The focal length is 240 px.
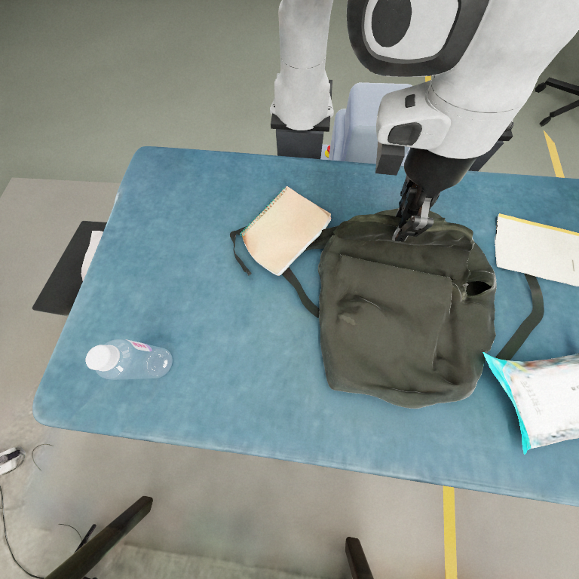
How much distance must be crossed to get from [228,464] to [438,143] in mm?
1359

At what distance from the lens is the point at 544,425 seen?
0.417 m

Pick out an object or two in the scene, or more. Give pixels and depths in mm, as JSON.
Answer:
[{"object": "white paper booklet", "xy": [549, 261], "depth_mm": 547}, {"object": "dark backpack", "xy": [408, 320], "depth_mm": 488}, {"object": "tan spiral notebook", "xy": [282, 231], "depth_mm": 578}, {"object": "clear water bottle", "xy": [133, 355], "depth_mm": 364}]

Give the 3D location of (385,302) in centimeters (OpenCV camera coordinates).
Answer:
(20.1, 2.8, 50.4)

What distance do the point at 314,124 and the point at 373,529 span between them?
5.095 feet

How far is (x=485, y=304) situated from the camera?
49.7 centimetres

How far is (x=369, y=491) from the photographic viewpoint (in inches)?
41.95

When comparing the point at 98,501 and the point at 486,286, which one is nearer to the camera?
the point at 486,286

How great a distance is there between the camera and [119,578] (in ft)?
3.249

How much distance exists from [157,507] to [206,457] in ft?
0.901

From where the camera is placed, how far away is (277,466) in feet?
3.622

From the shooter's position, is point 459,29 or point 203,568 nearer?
point 459,29

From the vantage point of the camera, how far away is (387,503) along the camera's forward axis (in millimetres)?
1051

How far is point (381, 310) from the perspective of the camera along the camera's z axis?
0.481 m

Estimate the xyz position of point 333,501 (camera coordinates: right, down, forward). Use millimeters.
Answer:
(193, 931, 1057)

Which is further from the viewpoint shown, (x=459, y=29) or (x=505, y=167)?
(x=505, y=167)

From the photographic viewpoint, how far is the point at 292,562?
995 mm

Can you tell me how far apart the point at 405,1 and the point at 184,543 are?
1634 mm
